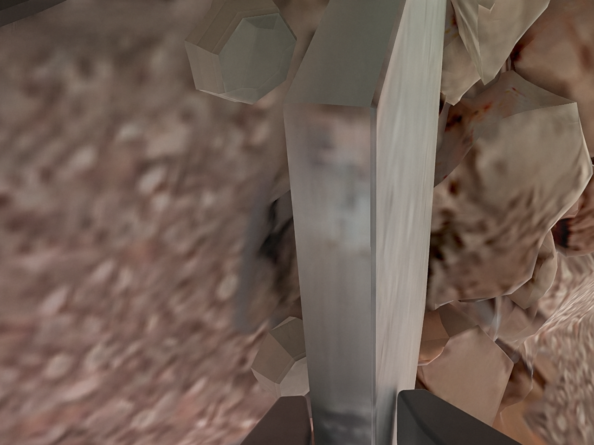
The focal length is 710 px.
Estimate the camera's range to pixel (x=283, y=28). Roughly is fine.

0.12 metres.

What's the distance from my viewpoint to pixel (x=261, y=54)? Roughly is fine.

0.12 metres.

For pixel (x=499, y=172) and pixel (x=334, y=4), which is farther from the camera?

Pixel (x=499, y=172).

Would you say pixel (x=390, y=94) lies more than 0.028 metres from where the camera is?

Yes.

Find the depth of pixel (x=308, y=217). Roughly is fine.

0.06 metres.

